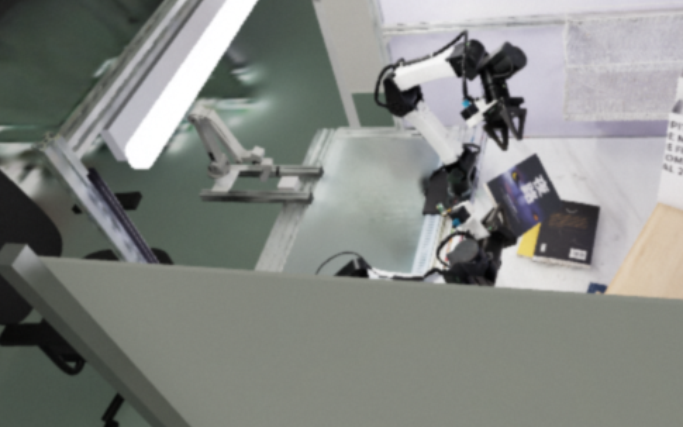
Query: Please give distance of the dark book at pixel (x=521, y=196) from the black book at pixel (x=571, y=230).
Result: 0.30 meters
Query: what depth is the spot at (x=282, y=197) at
Result: 2.12 meters
Query: how far away is the white mesh basket at pixel (x=652, y=61) from the camera in this shot
Result: 1.73 meters
Query: quick q: the dark book at pixel (x=521, y=196) under 0.7 meters from the cam? True or false?
Result: False
Query: Estimate the camera's range to the black book at pixel (x=571, y=230).
Result: 1.74 meters
Query: Tell me how far into the scene the spot at (x=441, y=155) sits, measured from the camera.
Result: 1.86 meters
Query: Which is nearer in depth, the spot at (x=109, y=360) or the spot at (x=386, y=34)?
Result: The spot at (x=109, y=360)
Query: Where along the depth axis is the spot at (x=47, y=330), counting from the camera?
Result: 2.10 meters
